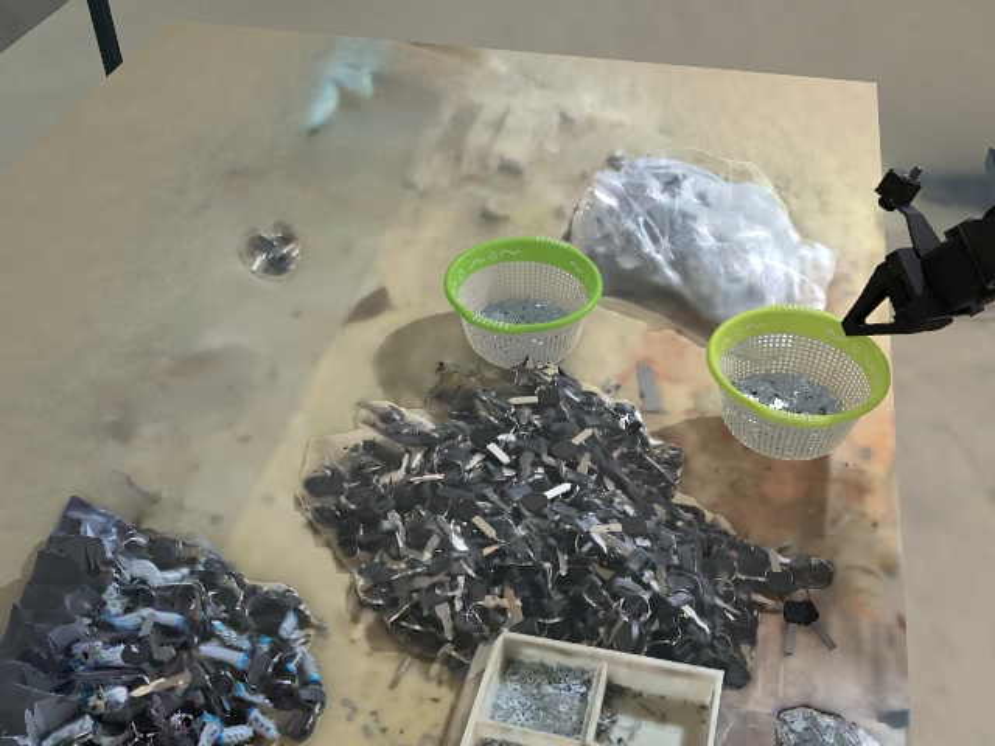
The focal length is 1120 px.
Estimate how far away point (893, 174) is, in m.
0.966
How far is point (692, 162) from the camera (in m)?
1.379
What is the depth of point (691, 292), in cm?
117.8
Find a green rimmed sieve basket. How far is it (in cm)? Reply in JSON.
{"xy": [740, 324], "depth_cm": 103.7}
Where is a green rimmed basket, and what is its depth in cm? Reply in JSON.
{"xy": [532, 249], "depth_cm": 117.9}
